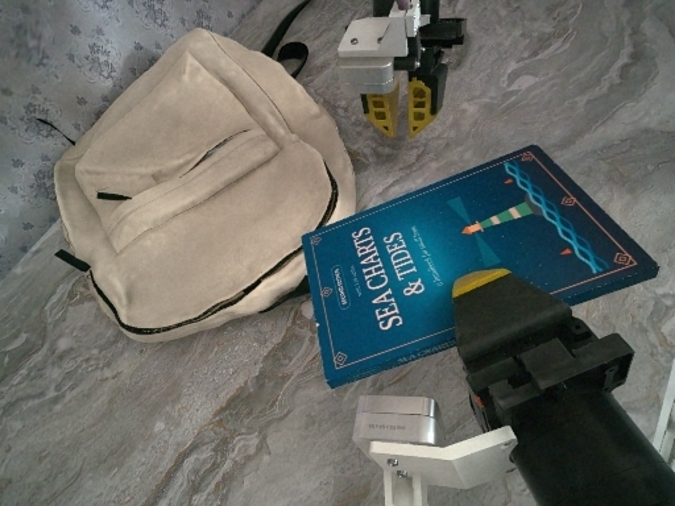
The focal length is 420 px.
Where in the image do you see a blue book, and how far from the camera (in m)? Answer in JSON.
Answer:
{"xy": [357, 289], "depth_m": 0.301}

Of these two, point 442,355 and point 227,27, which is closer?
point 442,355

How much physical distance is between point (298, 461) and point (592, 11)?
0.61m

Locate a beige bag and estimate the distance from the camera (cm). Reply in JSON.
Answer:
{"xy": [191, 251], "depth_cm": 45.1}

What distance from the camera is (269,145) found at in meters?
0.51

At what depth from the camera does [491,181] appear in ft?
1.07

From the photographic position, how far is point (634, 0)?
51.7 centimetres

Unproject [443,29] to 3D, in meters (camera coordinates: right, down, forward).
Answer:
(0.082, -0.173, 0.328)

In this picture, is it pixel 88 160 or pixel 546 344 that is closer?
pixel 546 344

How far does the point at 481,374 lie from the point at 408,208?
169 mm

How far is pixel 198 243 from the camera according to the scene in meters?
0.46

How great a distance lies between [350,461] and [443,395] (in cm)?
9.3

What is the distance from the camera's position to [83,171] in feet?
1.75

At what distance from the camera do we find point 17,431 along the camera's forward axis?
435mm

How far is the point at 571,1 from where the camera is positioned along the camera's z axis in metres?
0.54

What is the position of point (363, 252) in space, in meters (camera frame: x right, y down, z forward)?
(0.020, -0.001, 0.323)

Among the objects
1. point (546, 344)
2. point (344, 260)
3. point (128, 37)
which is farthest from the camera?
point (128, 37)

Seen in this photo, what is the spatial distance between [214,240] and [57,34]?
1.121ft

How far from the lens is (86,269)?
0.46 meters
